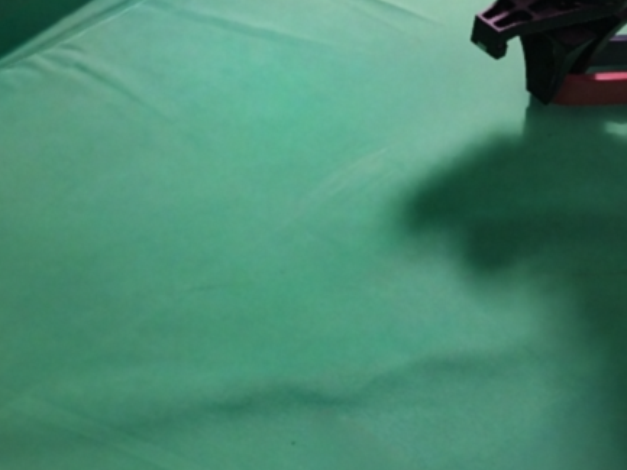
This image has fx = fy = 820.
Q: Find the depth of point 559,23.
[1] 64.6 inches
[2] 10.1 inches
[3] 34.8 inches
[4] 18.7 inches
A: [4]
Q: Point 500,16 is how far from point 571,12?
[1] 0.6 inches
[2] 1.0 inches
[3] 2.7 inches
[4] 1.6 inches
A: [4]
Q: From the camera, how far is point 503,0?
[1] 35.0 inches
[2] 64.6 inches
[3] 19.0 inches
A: [3]
